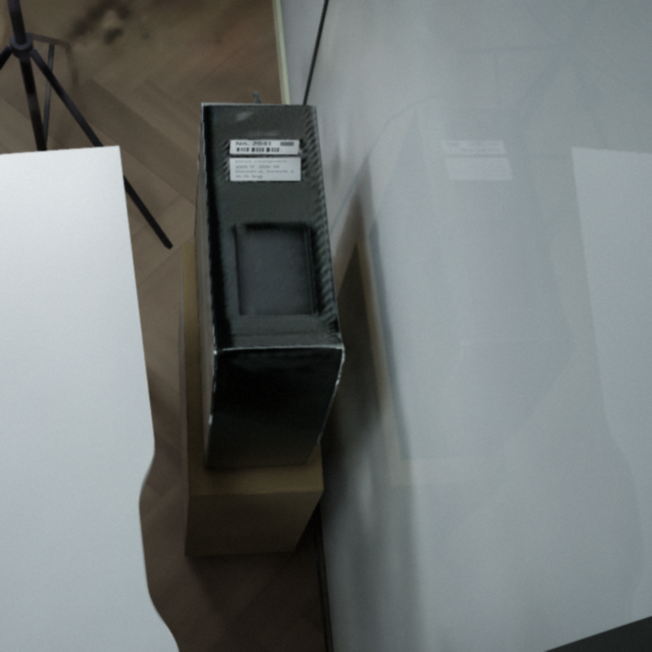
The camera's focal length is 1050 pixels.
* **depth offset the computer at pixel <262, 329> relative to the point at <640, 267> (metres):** 0.65
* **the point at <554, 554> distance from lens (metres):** 0.88
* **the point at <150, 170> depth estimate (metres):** 2.39
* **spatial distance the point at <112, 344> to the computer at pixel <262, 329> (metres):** 0.22
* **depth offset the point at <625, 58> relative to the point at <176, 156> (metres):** -1.68
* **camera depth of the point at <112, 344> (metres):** 1.44
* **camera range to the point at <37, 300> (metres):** 1.45
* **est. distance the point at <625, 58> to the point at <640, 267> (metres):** 0.15
